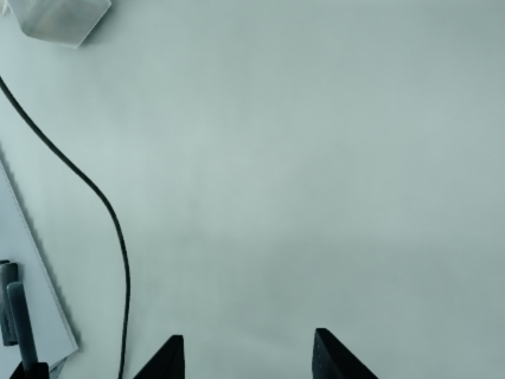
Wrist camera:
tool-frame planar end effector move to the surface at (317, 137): 51 millimetres to the right, 9 millimetres up
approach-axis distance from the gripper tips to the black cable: 194 millimetres
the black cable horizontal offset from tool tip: 111 millimetres to the left
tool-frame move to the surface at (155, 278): 85 millimetres to the left, 138 millimetres down, 232 millimetres forward
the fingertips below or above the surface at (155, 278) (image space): below
